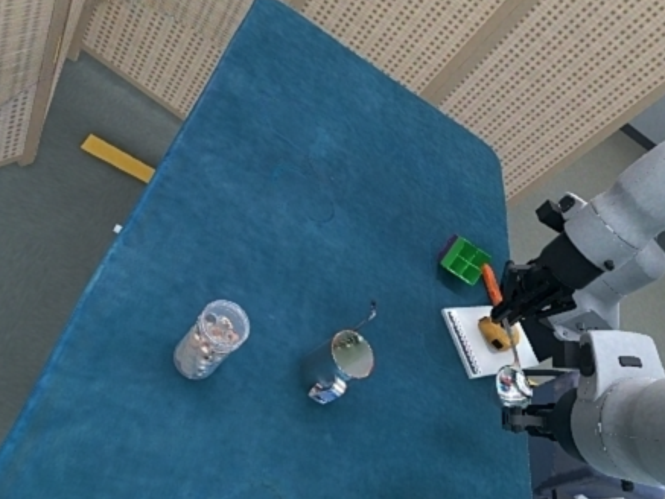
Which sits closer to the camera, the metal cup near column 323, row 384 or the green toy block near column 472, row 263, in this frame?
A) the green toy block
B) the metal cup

B

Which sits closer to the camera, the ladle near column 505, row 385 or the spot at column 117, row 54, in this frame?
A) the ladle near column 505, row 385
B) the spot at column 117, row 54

A

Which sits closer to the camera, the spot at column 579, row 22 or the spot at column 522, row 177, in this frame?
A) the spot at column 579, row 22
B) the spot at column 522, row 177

A

